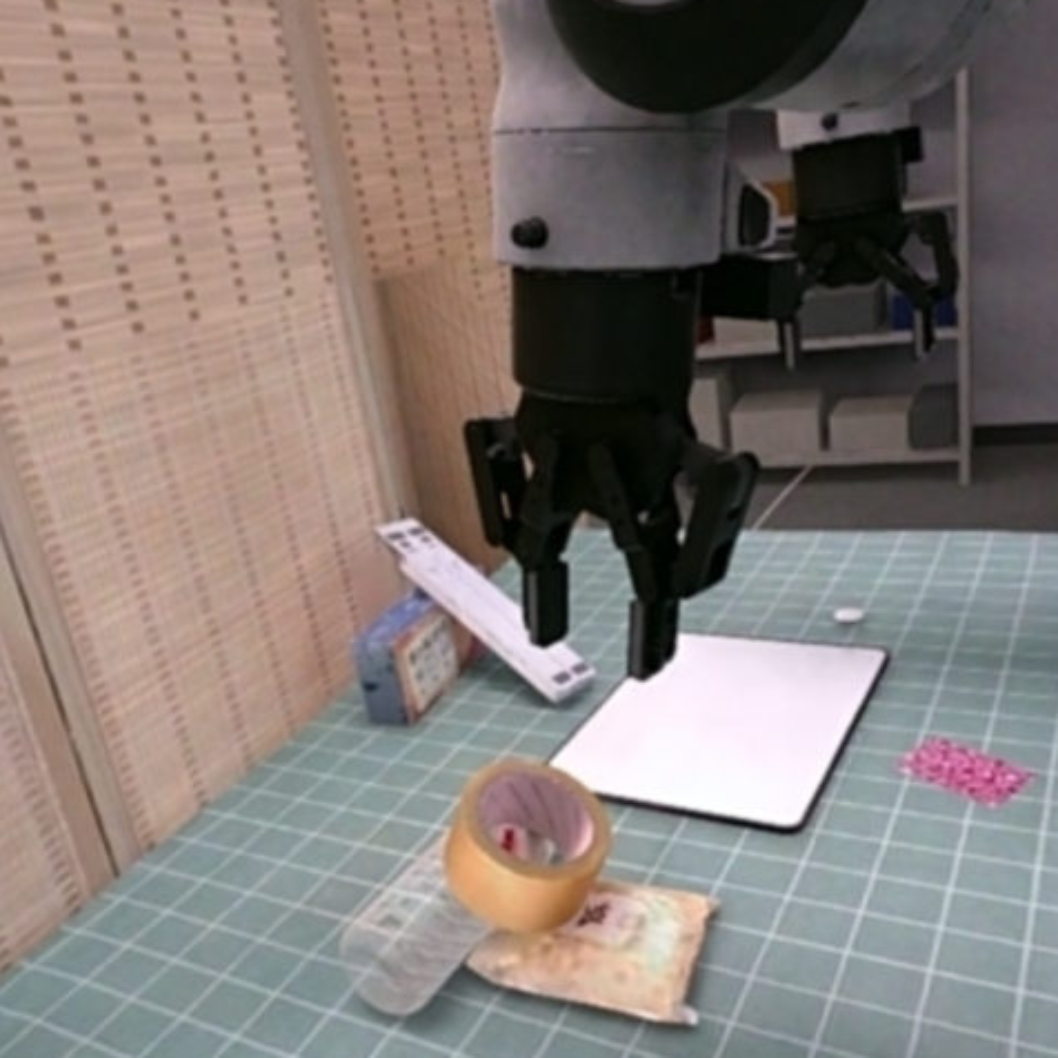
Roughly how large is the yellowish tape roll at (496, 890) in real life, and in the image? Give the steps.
True size: about 10.7 cm
Edge pixels: (500, 926), (553, 767)
Size in pixels = sqrt((553 - 500)^2 + (926 - 767)^2) = 168 px
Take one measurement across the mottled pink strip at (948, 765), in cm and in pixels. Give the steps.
True size: about 8.3 cm
Edge pixels: (911, 752), (1017, 791)
Size in pixels = sqrt((1017 - 911)^2 + (791 - 752)^2) = 113 px
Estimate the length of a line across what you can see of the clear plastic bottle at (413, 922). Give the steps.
True size: about 6.5 cm
Edge pixels: (382, 891), (457, 966)
Size in pixels = sqrt((457 - 382)^2 + (966 - 891)^2) = 106 px
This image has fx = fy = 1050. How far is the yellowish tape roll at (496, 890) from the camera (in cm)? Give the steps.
Distance = focal length * true size / size in pixels = 1050 * 10.7 / 168 = 66.9 cm
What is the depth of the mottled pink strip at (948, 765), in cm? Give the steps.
Distance = focal length * true size / size in pixels = 1050 * 8.3 / 113 = 77.1 cm
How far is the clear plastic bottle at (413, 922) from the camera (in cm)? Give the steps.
Distance = focal length * true size / size in pixels = 1050 * 6.5 / 106 = 64.4 cm
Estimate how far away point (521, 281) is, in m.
0.400
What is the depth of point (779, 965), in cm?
63.3
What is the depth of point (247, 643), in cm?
98.9
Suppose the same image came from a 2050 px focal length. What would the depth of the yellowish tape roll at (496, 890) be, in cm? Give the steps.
Distance = focal length * true size / size in pixels = 2050 * 10.7 / 168 = 130.6 cm
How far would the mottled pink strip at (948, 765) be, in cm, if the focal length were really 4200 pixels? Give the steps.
Distance = focal length * true size / size in pixels = 4200 * 8.3 / 113 = 308.5 cm
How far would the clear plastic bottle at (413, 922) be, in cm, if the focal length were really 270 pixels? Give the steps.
Distance = focal length * true size / size in pixels = 270 * 6.5 / 106 = 16.6 cm
